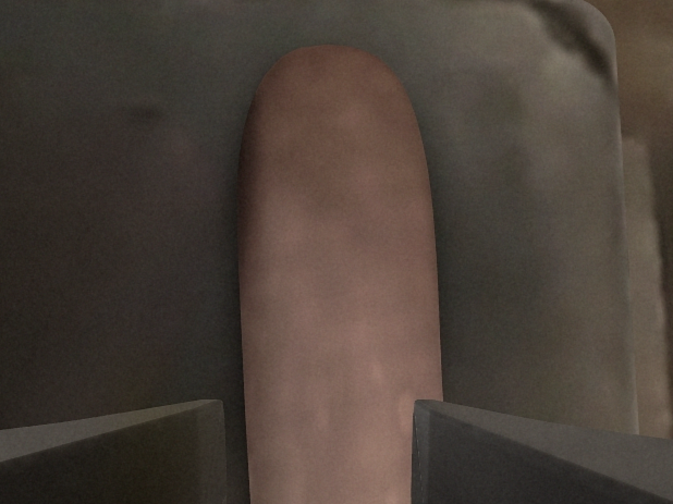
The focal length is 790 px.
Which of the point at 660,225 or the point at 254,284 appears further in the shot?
the point at 660,225

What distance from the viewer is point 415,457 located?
89mm

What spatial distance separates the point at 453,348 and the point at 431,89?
0.05m

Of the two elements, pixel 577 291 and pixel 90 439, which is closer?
pixel 90 439

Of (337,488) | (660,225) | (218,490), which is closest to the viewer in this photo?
(218,490)

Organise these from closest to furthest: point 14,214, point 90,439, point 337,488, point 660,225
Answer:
point 90,439 < point 337,488 < point 14,214 < point 660,225

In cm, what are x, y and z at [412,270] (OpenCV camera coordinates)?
(1.4, 0.3, 14.6)

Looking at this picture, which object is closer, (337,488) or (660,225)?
(337,488)

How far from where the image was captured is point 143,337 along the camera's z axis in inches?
5.85

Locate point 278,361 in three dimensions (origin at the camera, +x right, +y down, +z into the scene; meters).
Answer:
(-0.010, 0.020, 0.141)

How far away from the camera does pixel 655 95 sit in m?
0.36

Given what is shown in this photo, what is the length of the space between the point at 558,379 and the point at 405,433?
3.1cm

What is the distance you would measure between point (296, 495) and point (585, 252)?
7.1 centimetres

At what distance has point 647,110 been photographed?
0.36 m

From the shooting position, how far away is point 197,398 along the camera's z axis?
0.15 m

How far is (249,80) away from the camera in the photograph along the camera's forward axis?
0.531 feet

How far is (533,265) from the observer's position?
0.498 ft

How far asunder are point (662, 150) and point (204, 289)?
272 mm

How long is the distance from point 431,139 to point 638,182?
0.23 metres

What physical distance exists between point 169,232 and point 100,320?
0.069ft

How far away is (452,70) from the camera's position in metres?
0.16

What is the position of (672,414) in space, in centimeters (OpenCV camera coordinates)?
(13.9, 6.7, 32.6)

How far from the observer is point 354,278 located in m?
0.14
